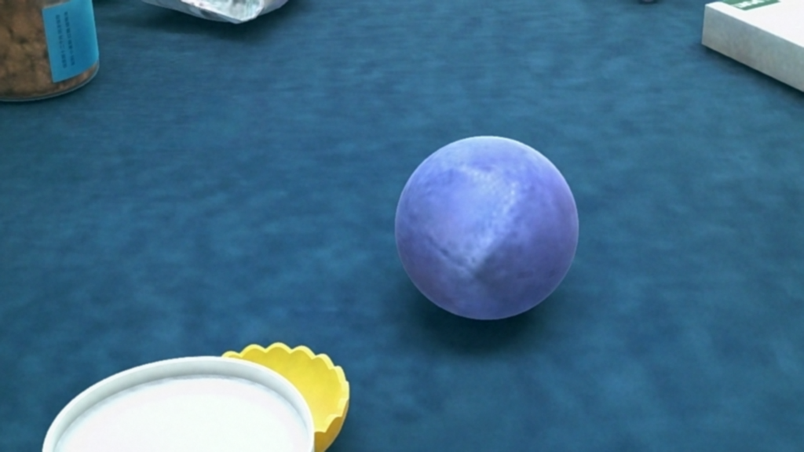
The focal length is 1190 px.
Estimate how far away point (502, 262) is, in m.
0.373
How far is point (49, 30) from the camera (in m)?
0.547
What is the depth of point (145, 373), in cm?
25.2
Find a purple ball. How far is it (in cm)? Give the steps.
Position in the image: (459, 244)
Edges: (395, 227), (578, 227)
Span in the image = 578 - 395 = 183 px
Real span ~ 6.0 cm
Distance from the camera = focal length * real span / span in the image = 1190 * 6.0 / 183 = 39.0 cm
